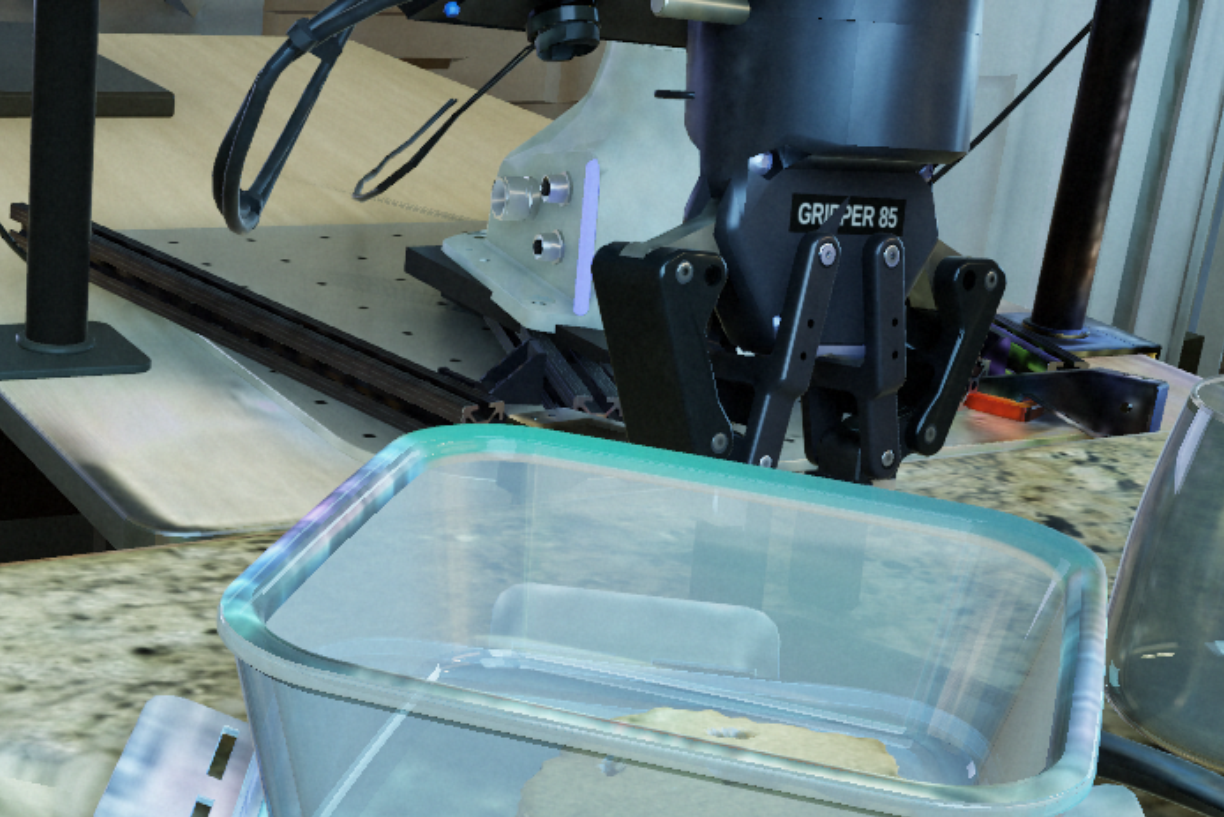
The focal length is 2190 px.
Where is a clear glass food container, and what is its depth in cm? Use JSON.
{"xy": [591, 590], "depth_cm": 53.1}
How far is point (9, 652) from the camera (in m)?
0.56
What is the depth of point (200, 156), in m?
1.56
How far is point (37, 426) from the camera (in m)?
0.98
